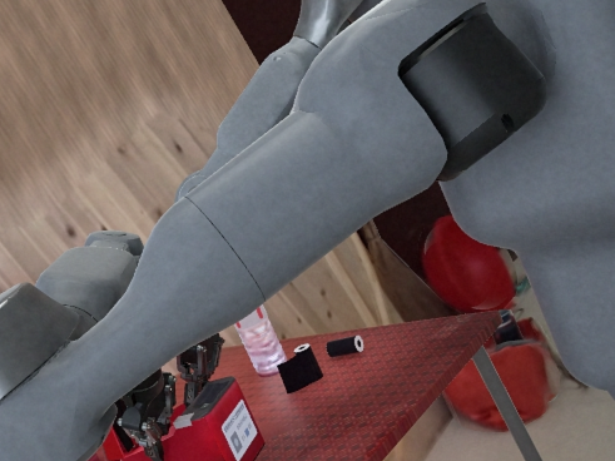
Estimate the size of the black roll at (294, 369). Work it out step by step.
Real size ≈ 6.8 cm
Edges: (280, 376), (316, 360)
Apparent size = sqrt((316 - 280)^2 + (376 - 360)^2) = 39 px
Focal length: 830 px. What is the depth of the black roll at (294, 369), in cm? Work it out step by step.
Distance = focal length * real size / apparent size = 830 * 6.8 / 39 = 144.7 cm
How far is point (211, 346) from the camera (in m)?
1.14
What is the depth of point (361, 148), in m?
0.51
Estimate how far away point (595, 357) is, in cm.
69.0
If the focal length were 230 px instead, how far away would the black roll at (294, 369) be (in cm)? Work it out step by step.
Distance = focal length * real size / apparent size = 230 * 6.8 / 39 = 40.1 cm
